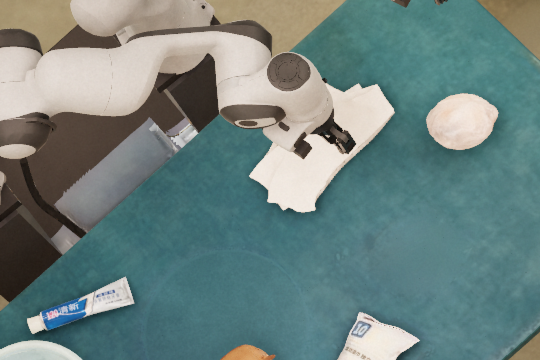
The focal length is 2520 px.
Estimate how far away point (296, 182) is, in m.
4.59
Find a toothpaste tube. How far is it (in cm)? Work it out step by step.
Position in the image: (47, 317)
Edges: (40, 320), (129, 290)
Size in pixels = sqrt((129 - 40)^2 + (320 - 290)^2) = 94 px
True size ≈ 17.1 cm
Distance from the camera = focal length * true size / size in pixels = 2520 * 17.1 / 94 = 458.4 cm
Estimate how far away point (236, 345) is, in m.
4.54
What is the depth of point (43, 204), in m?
4.82
